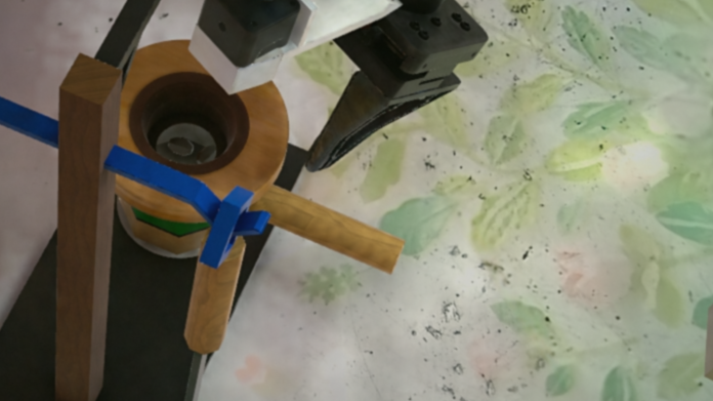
Would you say pixel (469, 149) lies more than 100 in from where the camera is? (yes/no) -> no
Q: distance between pixel (469, 149) and the mill at pixel (365, 248)? -> approx. 5.1 in
Where along the depth axis is pixel (661, 95), counting from the camera? -> approx. 45.1 in
The mill at pixel (365, 248) — depth? -> approx. 39.7 in
